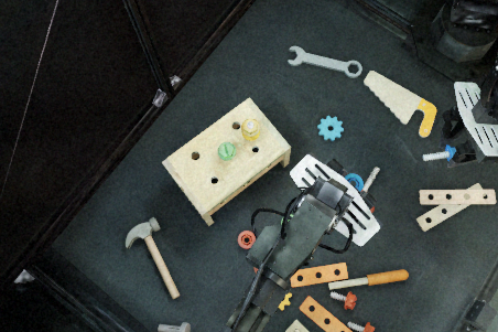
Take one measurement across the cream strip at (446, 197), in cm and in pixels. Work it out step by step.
Physical size ≈ 15.1 cm
Opposite edges: (419, 197), (495, 197)
Apparent size = 495 - 419 = 76 px
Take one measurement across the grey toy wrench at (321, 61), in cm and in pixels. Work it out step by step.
Physical size ≈ 14.2 cm
Opposite edges: (297, 56), (362, 70)
Apparent size = √((362 - 297)² + (70 - 56)²) = 66 px
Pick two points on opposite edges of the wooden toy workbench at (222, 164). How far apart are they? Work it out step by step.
Physical size ≈ 20.5 cm
Opposite edges: (185, 194), (273, 125)
Apparent size = √((273 - 185)² + (194 - 125)²) = 112 px
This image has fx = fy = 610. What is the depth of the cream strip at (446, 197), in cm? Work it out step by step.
Distance from the camera = focal length · physical size / apparent size = 610 · 15.1 / 76 = 121.2 cm
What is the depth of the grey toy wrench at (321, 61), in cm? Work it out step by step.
Distance from the camera = focal length · physical size / apparent size = 610 · 14.2 / 66 = 131.2 cm
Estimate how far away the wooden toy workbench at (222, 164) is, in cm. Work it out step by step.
Distance from the camera = focal length · physical size / apparent size = 610 · 20.5 / 112 = 111.7 cm
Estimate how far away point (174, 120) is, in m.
1.282
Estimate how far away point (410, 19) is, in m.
1.366
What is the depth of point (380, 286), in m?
1.165
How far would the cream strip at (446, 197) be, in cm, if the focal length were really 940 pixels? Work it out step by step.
Distance from the camera = focal length · physical size / apparent size = 940 · 15.1 / 76 = 186.8 cm
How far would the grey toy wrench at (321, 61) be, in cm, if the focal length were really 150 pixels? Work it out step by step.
Distance from the camera = focal length · physical size / apparent size = 150 · 14.2 / 66 = 32.3 cm
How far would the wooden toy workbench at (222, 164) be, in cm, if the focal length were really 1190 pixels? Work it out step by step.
Distance from the camera = focal length · physical size / apparent size = 1190 · 20.5 / 112 = 217.8 cm
